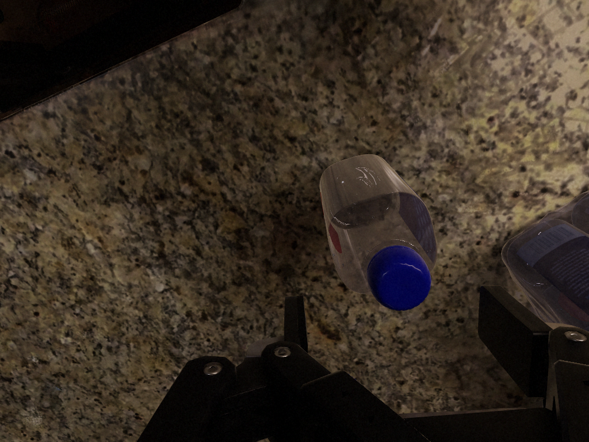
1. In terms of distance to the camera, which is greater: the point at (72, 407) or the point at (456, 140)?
point at (72, 407)
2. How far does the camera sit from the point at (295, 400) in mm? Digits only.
97
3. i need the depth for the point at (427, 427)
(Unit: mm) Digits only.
88
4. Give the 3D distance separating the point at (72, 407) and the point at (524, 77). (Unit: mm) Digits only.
558
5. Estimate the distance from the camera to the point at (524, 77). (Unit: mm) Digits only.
347
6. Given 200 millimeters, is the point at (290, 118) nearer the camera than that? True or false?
false
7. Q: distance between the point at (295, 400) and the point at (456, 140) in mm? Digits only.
322
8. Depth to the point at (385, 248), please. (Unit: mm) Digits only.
224
